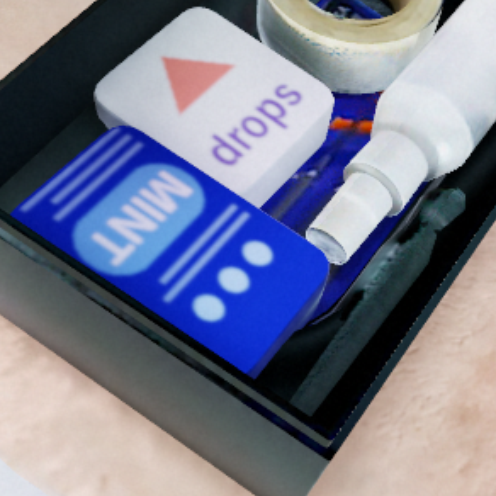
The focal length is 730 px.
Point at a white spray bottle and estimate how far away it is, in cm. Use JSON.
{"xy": [457, 97], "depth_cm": 19.8}
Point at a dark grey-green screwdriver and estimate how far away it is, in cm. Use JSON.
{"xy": [389, 289], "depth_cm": 19.3}
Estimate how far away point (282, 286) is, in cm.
17.6
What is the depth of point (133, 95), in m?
0.197
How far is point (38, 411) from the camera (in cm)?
21.9
